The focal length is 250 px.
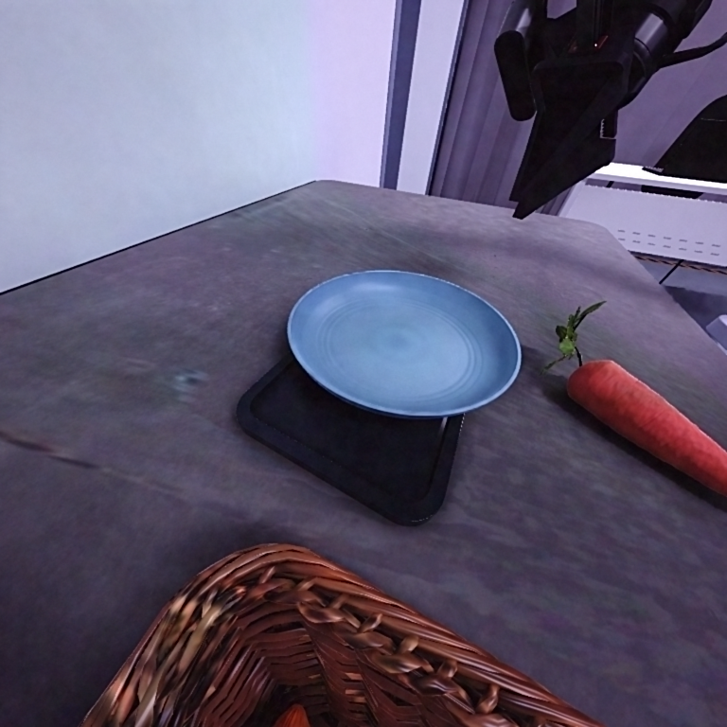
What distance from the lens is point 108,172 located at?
0.33 metres

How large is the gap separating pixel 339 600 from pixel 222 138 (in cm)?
66.6

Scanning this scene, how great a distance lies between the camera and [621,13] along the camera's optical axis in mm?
174

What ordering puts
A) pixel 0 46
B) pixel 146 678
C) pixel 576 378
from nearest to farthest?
pixel 146 678
pixel 576 378
pixel 0 46

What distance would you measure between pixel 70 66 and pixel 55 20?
0.03 meters

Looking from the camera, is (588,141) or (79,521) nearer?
(79,521)

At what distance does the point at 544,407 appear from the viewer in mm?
218

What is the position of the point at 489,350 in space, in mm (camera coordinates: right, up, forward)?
(118, 12, 237)

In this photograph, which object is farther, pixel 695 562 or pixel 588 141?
pixel 588 141

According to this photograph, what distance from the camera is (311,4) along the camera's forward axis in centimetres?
56.1

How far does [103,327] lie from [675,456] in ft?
1.60

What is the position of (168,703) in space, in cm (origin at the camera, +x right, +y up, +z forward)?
(-5.0, -8.8, 6.6)

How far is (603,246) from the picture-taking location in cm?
51.5

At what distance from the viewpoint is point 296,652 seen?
86 millimetres

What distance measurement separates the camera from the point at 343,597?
0.08 meters

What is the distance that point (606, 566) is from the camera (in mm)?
142

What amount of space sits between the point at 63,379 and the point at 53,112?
31.2cm
